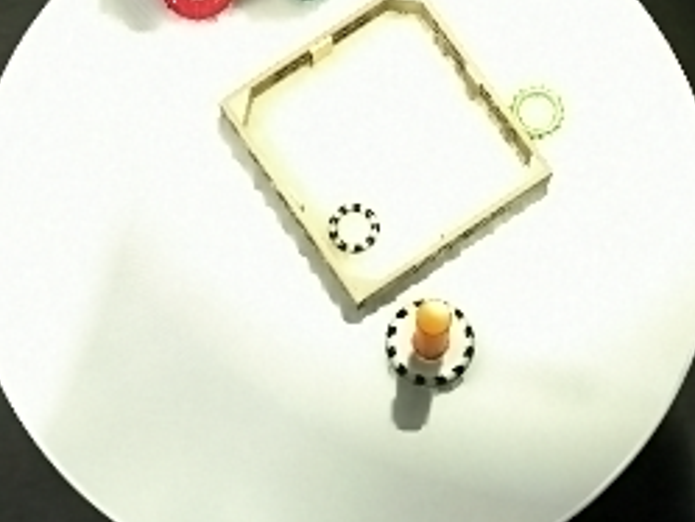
What's the camera depth reading for the red ring @ (174, 1)? -> 2.31 metres
What's the camera depth reading for the spot at (648, 1)? -> 3.43 metres
What's the depth of the spot at (32, 506) in this frame? -> 3.26 metres
Which is more close to camera, the spot at (693, 389) or the spot at (20, 166)? -> the spot at (20, 166)
please estimate depth for the spot at (551, 503) -> 2.20 metres
